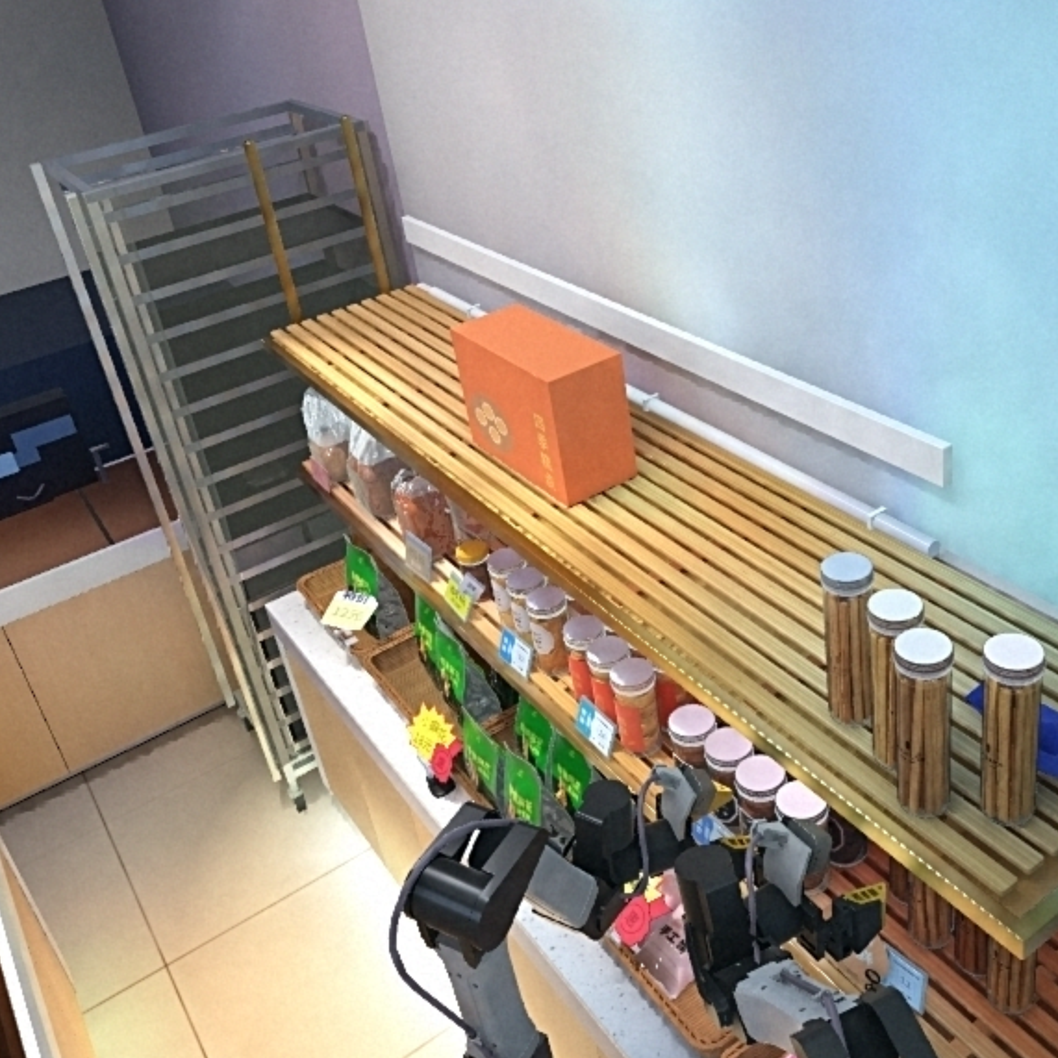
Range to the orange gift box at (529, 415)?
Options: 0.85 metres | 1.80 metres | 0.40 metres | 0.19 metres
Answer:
1.80 metres
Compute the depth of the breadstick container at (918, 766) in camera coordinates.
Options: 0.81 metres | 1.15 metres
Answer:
1.15 metres
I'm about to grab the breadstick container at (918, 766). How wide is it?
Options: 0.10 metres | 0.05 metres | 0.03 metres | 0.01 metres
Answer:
0.05 metres
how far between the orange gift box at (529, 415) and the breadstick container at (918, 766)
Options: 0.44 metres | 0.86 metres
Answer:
0.86 metres
